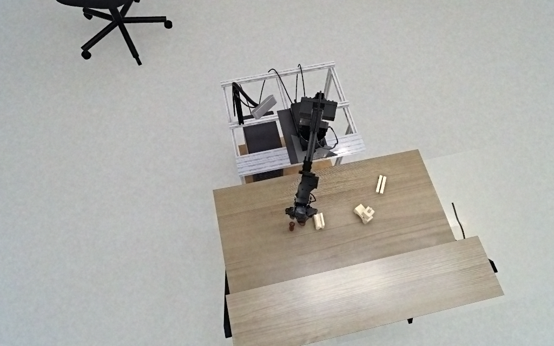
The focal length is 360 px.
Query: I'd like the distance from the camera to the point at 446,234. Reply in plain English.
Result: 128 centimeters from the camera.
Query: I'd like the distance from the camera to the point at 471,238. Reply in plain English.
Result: 114 centimeters from the camera.
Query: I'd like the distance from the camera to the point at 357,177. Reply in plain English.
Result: 136 centimeters from the camera.
